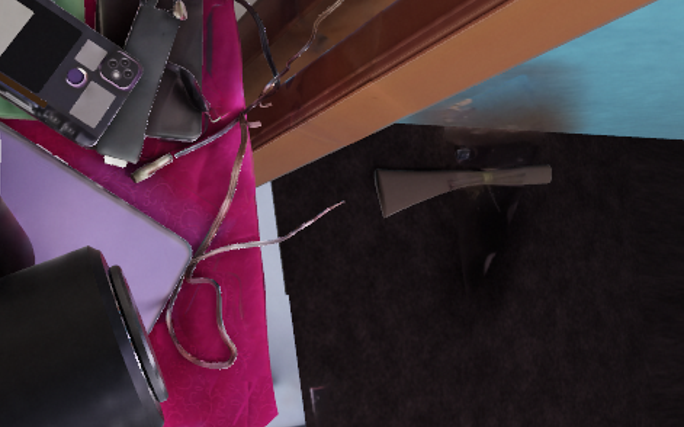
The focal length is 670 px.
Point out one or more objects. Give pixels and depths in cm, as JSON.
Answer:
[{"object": "dark gray flat strip", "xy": [153, 35], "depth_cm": 45.8}]

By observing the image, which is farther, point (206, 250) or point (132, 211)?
point (206, 250)

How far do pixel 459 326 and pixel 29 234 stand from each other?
93.9cm

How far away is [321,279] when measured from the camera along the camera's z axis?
109.7cm

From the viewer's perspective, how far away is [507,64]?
19.39 inches

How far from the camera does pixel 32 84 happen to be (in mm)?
407

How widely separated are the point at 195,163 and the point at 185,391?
0.161 meters

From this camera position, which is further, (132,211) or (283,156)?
(283,156)

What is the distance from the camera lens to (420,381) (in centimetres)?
116.8

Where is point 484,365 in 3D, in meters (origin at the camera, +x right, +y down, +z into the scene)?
(0.255, 0.275, 1.249)

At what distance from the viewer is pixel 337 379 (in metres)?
1.083

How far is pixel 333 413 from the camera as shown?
1.069m

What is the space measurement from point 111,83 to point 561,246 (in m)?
1.157

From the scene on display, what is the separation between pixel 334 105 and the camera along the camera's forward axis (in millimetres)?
535

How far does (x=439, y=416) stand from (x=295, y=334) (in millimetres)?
311

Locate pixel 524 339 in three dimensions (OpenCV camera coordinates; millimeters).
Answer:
(345, 238, 1313)

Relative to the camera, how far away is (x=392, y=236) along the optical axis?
1.188m
